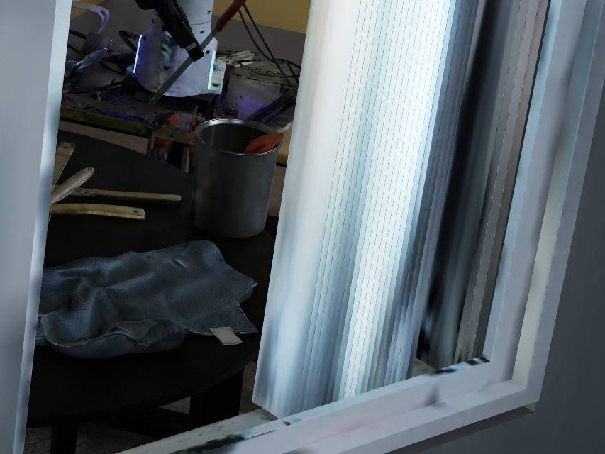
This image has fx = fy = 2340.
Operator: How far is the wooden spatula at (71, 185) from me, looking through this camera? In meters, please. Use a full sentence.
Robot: From where the picture was taken, the wooden spatula at (71, 185) is about 3.89 m away.
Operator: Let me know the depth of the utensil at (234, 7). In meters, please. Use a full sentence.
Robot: The utensil at (234, 7) appears at a camera distance of 3.79 m.
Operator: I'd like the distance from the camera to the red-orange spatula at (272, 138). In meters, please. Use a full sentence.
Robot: The camera sees the red-orange spatula at (272, 138) at a depth of 3.79 m.
